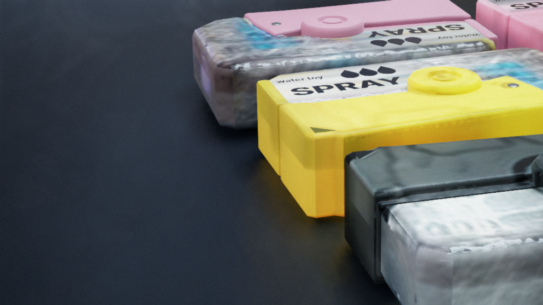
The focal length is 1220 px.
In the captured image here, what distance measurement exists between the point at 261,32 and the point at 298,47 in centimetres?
2.1

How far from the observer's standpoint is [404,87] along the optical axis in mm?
339

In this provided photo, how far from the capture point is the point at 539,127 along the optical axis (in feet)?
1.054

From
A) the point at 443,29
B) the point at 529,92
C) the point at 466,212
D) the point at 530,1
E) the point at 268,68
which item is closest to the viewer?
the point at 466,212

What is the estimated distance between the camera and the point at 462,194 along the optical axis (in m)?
0.272

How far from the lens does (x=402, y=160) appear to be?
28.6 centimetres

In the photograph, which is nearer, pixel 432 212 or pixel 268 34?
pixel 432 212

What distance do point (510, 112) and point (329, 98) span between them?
0.049m

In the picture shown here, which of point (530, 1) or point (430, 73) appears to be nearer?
point (430, 73)

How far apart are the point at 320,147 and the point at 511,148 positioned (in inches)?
1.86

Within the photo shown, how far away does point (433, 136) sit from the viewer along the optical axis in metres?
0.312

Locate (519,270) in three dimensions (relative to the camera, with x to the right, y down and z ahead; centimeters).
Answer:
(5.0, 2.4, 24.7)

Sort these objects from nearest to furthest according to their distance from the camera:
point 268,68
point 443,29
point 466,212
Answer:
point 466,212, point 268,68, point 443,29

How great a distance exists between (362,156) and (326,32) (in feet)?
0.343

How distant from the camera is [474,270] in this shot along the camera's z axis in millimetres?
245

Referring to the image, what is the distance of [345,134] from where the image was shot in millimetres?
304

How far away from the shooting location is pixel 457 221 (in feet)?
0.840

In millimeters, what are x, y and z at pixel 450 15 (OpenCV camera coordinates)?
(60, -46, 405)

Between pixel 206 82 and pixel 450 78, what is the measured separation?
8.6 centimetres

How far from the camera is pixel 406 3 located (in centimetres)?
41.9

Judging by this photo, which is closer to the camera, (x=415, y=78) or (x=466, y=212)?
(x=466, y=212)

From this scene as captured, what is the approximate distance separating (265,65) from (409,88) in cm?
5.0

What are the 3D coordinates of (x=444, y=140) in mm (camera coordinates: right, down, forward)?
(45, -3, 314)
